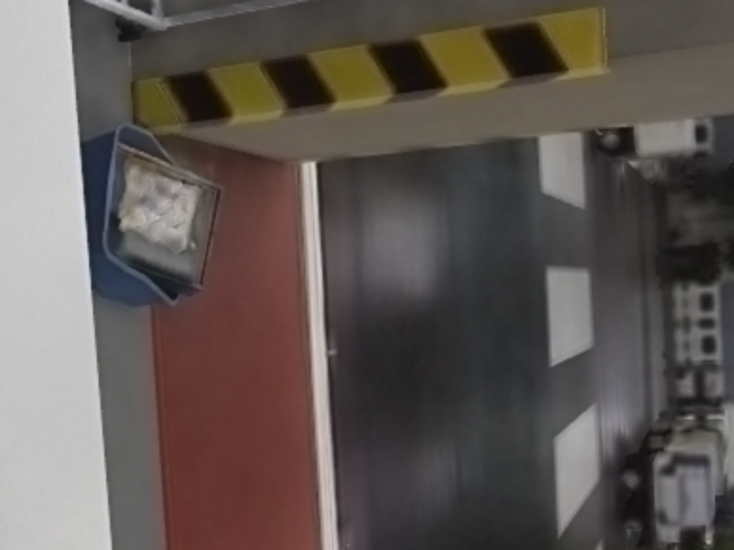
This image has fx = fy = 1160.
(1) how far between the blue bin seen at (103, 156) and the spot at pixel (482, 23)
[feet] Just the number.
Solution: 2.0
(2) Tell me how far into the scene the spot at pixel (234, 48) sits, measured from the camera. [feet] Just the number.
Solution: 6.6
(3) Tell me the distance from the camera to the blue bin seen at (103, 156). [feet] Just the number.
Solution: 5.9
(4) Along the viewing direction, how far away is the spot at pixel (0, 448)? [feet] Just the number.
Solution: 1.0
(5) Now determine: the spot at pixel (33, 8) or the spot at pixel (450, 67), which is farther from the camera?
Solution: spot at pixel (450, 67)
(6) The spot at pixel (2, 270) is how far from the camera? [feet] Just the number.
Solution: 1.0
